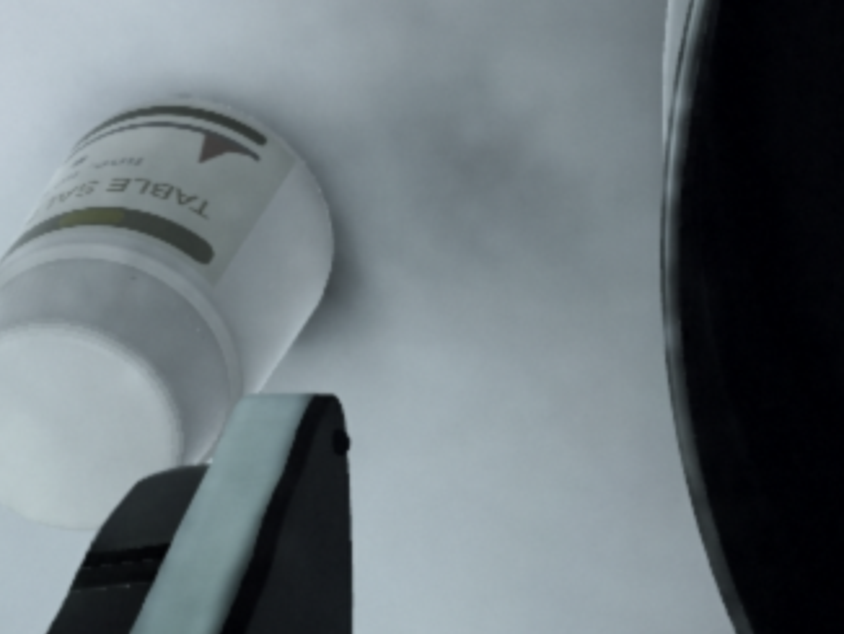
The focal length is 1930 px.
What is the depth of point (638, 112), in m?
0.296
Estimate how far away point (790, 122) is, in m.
0.278
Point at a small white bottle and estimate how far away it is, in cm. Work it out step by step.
Location: (213, 221)
Edges: (44, 189), (289, 343)
Apparent size = √((289 − 44)² + (343 − 189)²) = 289 px
Real size ≈ 4.1 cm
Distance = focal length × real size ÷ apparent size = 1930 × 4.1 ÷ 289 = 27.4 cm
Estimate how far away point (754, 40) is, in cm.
27.0
